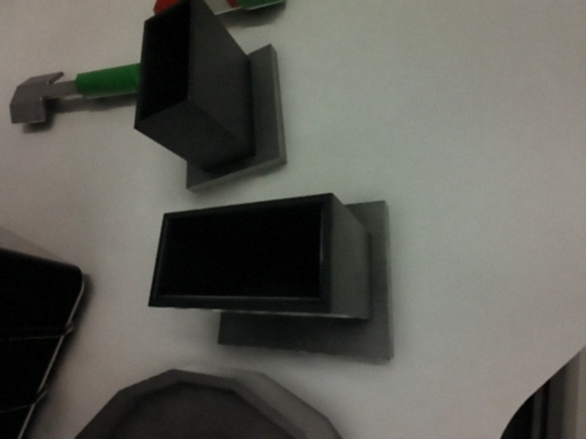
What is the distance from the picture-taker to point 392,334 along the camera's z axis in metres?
0.094

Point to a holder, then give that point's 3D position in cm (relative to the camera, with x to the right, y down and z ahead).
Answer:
(215, 118), at (-2.5, -3.3, 10.9)

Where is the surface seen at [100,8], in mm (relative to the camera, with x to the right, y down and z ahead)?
(-143, -156, 245)

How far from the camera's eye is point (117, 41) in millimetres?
219

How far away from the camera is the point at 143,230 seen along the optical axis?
15.6cm

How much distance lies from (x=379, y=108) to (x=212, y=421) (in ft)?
0.400

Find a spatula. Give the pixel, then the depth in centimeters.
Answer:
(95,85), 18.7 centimeters

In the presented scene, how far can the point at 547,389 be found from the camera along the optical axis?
1.591 feet

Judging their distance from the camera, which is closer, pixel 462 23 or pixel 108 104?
pixel 462 23

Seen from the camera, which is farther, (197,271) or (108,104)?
(108,104)

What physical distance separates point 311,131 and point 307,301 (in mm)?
82

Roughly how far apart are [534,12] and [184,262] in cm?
13.3

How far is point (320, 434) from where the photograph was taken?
0.087 meters

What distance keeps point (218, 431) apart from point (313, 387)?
0.116 ft

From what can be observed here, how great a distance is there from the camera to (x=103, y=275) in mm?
159

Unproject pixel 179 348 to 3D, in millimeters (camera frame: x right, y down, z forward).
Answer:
(-43, 50, 127)

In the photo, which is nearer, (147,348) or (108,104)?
(147,348)

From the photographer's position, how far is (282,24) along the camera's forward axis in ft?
0.508

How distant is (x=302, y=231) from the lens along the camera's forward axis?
3.60 inches
